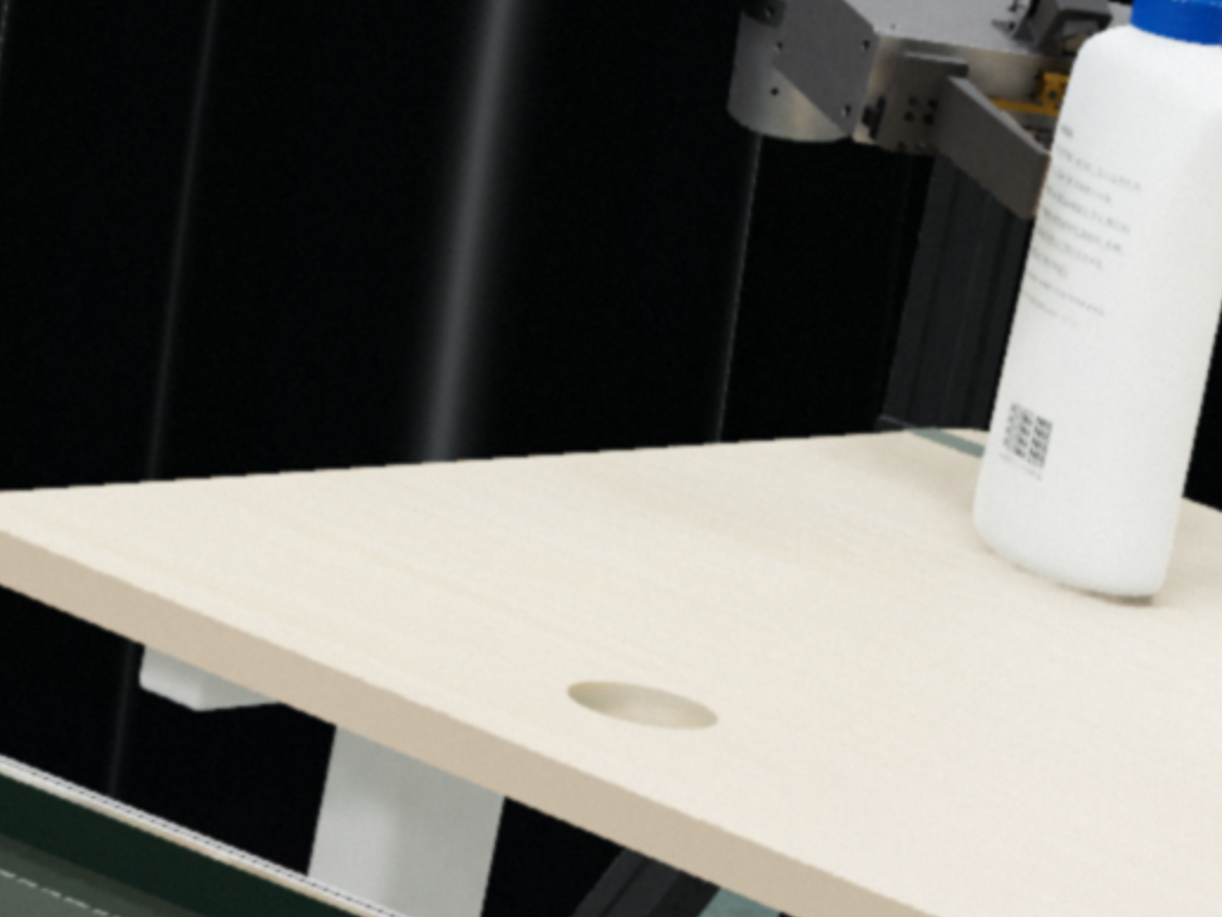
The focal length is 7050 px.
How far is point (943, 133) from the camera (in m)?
2.649
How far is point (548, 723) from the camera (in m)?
2.262
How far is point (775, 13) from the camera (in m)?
2.853
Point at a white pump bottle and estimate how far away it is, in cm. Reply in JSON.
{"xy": [1085, 472], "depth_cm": 259.6}
